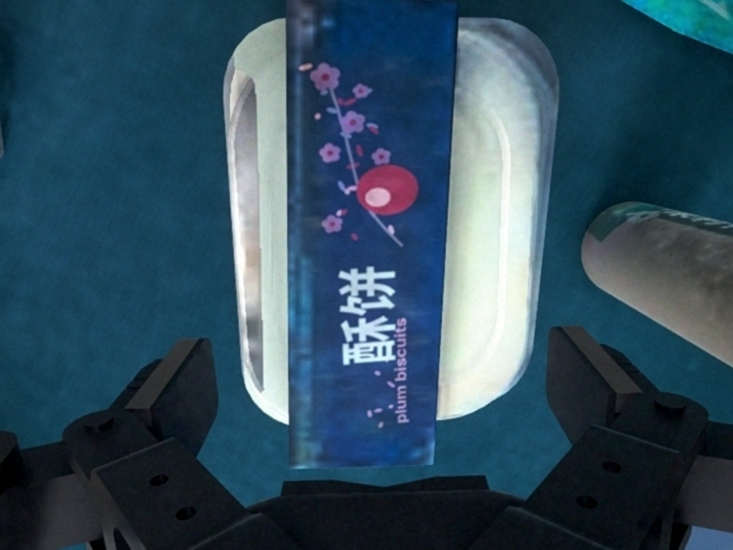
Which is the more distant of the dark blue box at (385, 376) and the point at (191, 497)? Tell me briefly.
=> The more distant is the dark blue box at (385, 376).
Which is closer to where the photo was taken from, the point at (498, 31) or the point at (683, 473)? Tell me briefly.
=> The point at (683, 473) sits closer.
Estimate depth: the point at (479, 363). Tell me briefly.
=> Somewhere near 0.257 meters.
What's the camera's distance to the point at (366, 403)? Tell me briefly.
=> Roughly 0.227 meters from the viewpoint.
